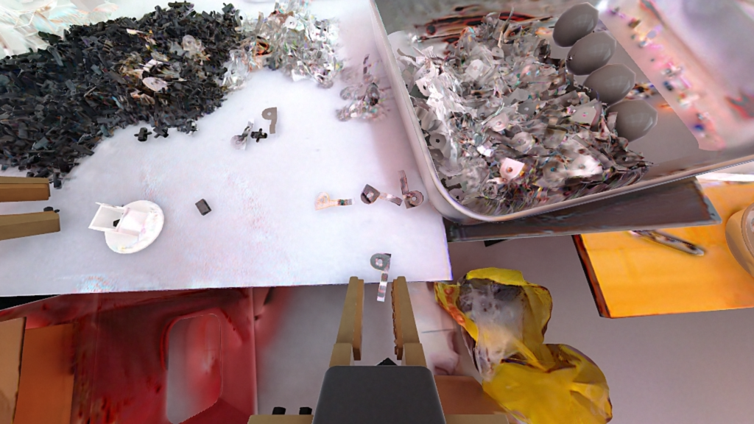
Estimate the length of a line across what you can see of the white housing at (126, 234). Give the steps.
Actual span ~ 3.0 cm
Opposite edges: (125, 205), (127, 253)
Apparent span = sqrt((127 - 125)**2 + (253 - 205)**2) = 48 px
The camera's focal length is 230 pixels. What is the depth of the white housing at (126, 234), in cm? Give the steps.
Depth = focal length * actual span / apparent span = 230 * 3.0 / 48 = 14.4 cm
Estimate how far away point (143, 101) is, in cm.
15.9
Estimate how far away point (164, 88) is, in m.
0.15
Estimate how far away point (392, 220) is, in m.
0.14
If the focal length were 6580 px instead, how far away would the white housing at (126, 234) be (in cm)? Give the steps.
Depth = focal length * actual span / apparent span = 6580 * 3.0 / 48 = 411.2 cm
